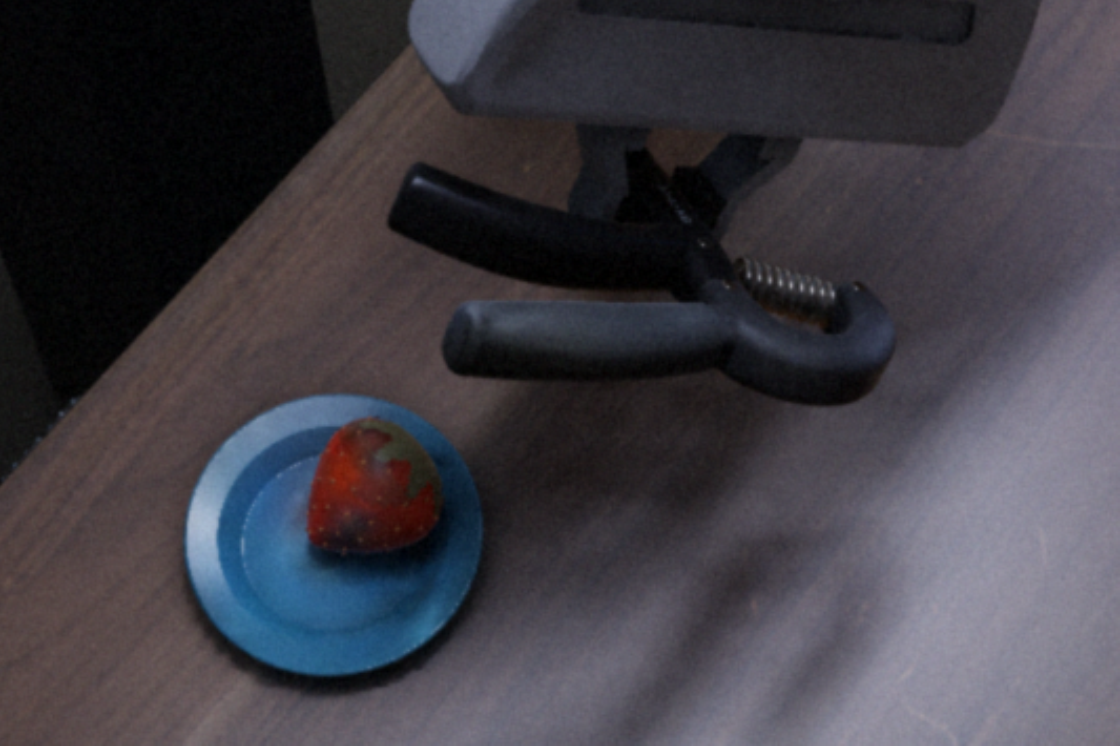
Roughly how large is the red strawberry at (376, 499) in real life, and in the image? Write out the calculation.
Actual span ≈ 4.3 cm
Opposite edges: (370, 552), (386, 422)
Apparent span = sqrt((386 - 370)^2 + (552 - 422)^2) = 131 px
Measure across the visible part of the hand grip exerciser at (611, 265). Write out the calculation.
Actual span ≈ 13.7 cm
Opposite edges: (435, 251), (869, 287)
Apparent span = sqrt((869 - 435)^2 + (287 - 251)^2) = 435 px
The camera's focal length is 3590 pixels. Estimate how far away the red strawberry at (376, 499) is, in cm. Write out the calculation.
Depth = focal length * actual span / apparent span = 3590 * 4.3 / 131 = 117.8 cm
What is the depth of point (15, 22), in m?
1.669
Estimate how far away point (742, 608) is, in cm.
117.8
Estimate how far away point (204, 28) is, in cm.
172.6
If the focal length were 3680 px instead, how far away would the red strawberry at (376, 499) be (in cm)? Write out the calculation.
Depth = focal length * actual span / apparent span = 3680 * 4.3 / 131 = 120.8 cm
